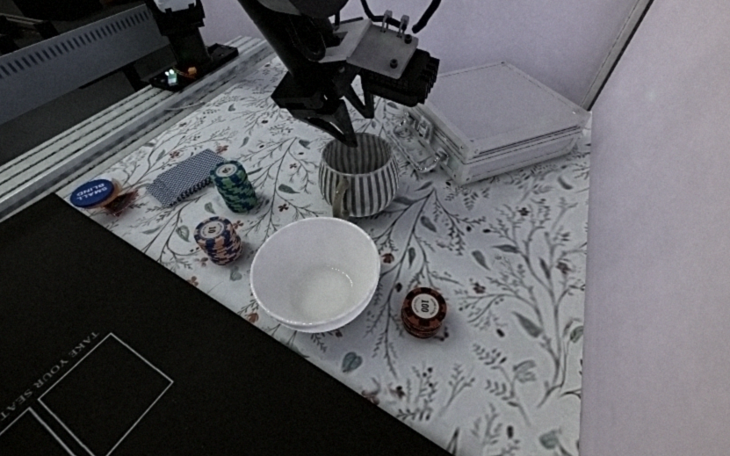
The surface at 297,372 or the blue small blind button seen at 90,199: which one is farther away from the camera? Answer: The blue small blind button seen at 90,199
What's the as-the-crow-flies distance from the white bowl seen at 330,289 to the silver poker case seen at 472,132? Answer: Approx. 27.7cm
Is the silver poker case seen at 472,132 further away from the camera than the white bowl seen at 330,289? Return a boolean. Answer: True
Verify: the surface at 274,315 has smaller depth from the camera than the surface at 309,221. Return a boolean. Answer: True
Does the surface at 447,425 lie beyond 10cm of the camera? Return a boolean. Answer: True
Figure out whether the surface at 504,445 or the surface at 517,358 is nearer the camera. Answer: The surface at 504,445
